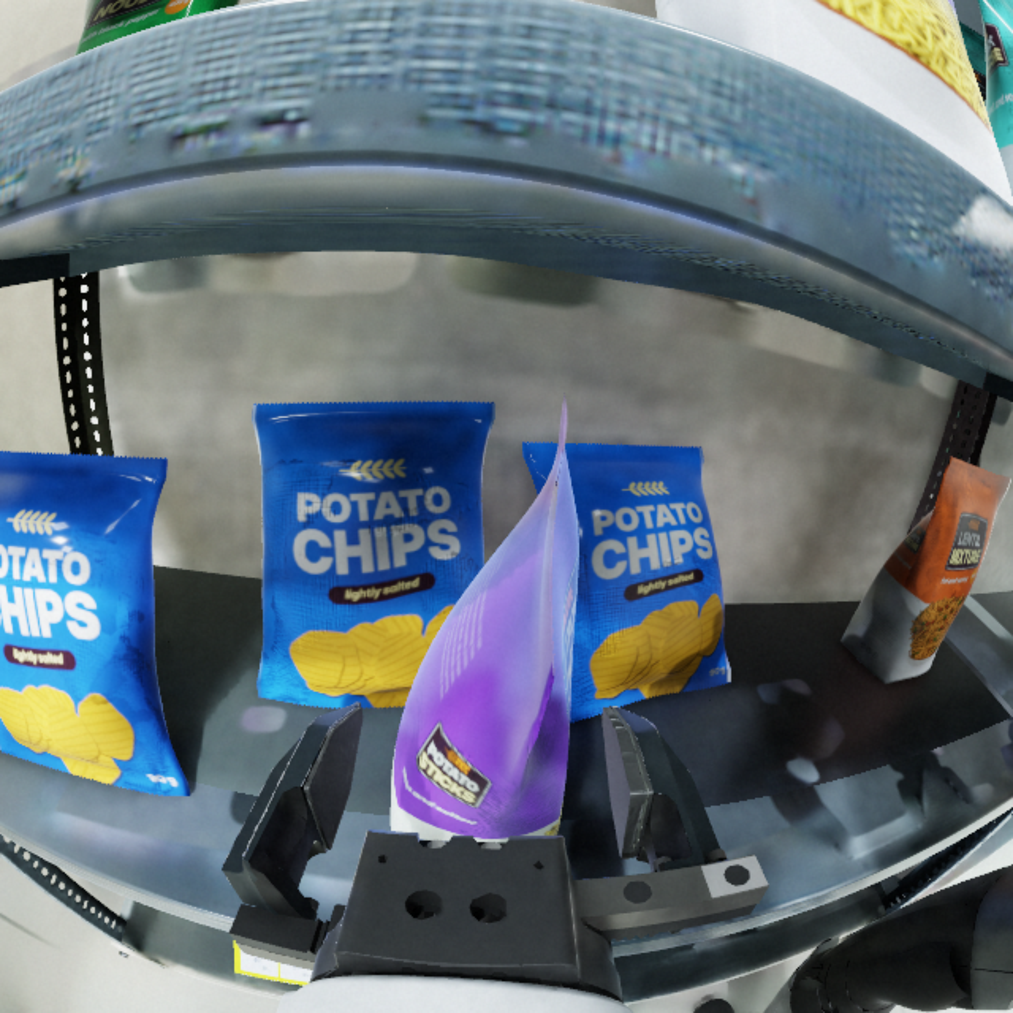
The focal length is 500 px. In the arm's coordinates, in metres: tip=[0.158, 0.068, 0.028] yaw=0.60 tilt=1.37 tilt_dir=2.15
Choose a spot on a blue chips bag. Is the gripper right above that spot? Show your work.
Blue chips bag: at (383, 477)
Spot straight below the gripper: (466, 850)
Gap right in the image ≈ -0.081 m
Gap up in the image ≈ 0.226 m
Image right, in the arm's axes = (cos(yaw), sin(yaw)) = (cos(0.60), sin(0.60)) = (0.825, 0.565)
Image up, in the arm's axes = (-sin(yaw), cos(yaw)) = (-0.565, 0.825)
Move = gap right × image right + gap up × image up = -0.081 × (0.825, 0.565) + 0.226 × (-0.565, 0.825) = (-0.195, 0.141) m
Target = tip + move = (0.158, 0.068) + (-0.195, 0.141) = (-0.037, 0.209) m
Length of the move = √((-0.195)² + 0.141²) = 0.241 m
Lined up (within 0.02 m)? 0.241 ≥ 0.02, so no
